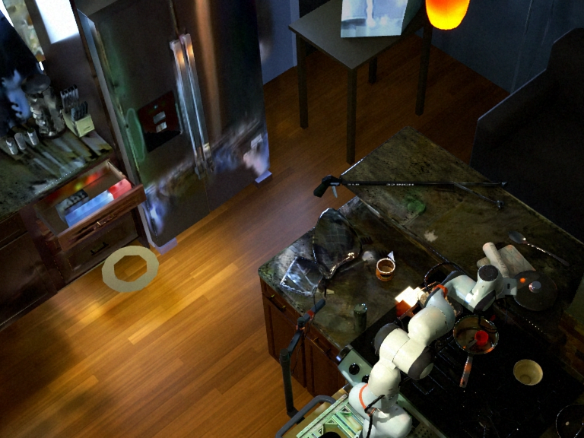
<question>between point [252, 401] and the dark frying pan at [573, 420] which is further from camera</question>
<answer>point [252, 401]</answer>
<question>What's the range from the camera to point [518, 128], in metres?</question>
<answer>4.81 m</answer>
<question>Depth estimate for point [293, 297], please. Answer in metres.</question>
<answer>3.62 m</answer>
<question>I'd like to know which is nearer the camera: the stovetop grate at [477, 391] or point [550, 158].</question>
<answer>the stovetop grate at [477, 391]</answer>
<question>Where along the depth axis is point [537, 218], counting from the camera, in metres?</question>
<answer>3.61 m</answer>
